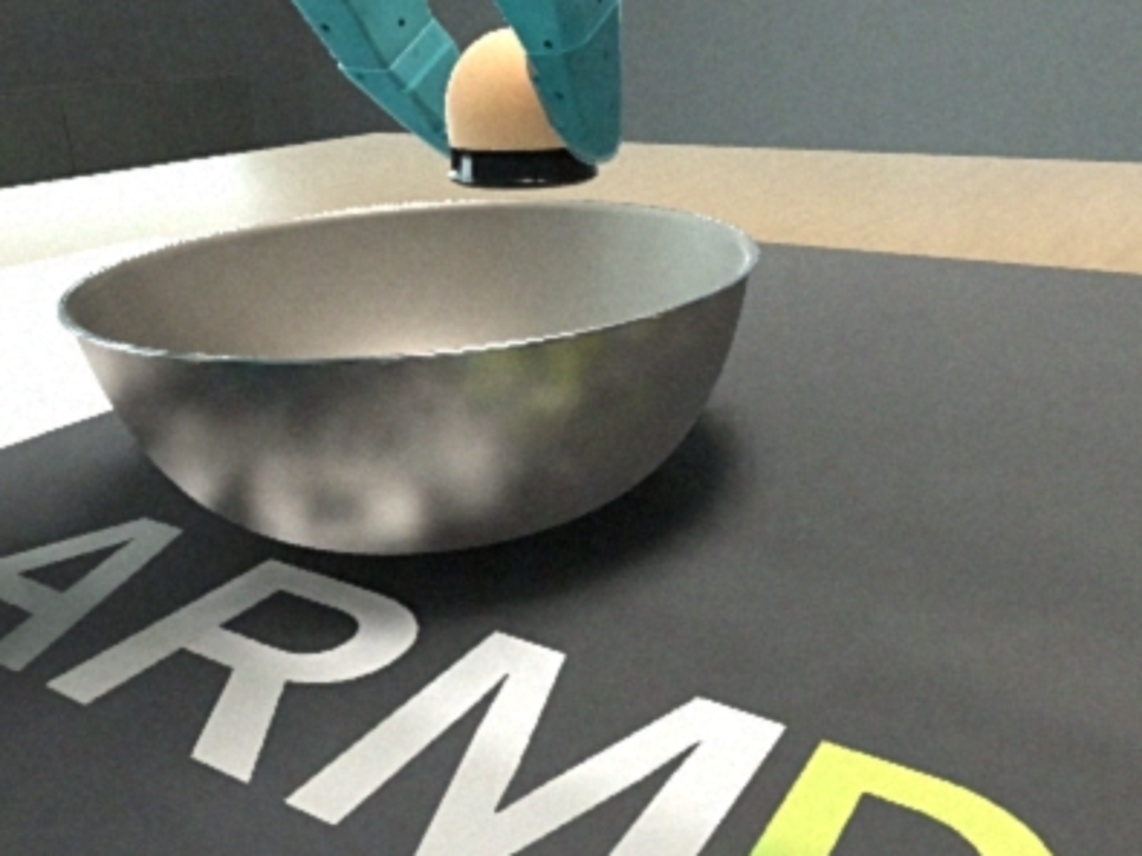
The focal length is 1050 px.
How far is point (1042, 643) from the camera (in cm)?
14.6
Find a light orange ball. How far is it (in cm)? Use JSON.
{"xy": [518, 131], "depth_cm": 17.0}
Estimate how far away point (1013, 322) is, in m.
0.290
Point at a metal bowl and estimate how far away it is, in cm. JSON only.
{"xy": [510, 310], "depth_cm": 25.0}
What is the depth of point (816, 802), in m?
0.118
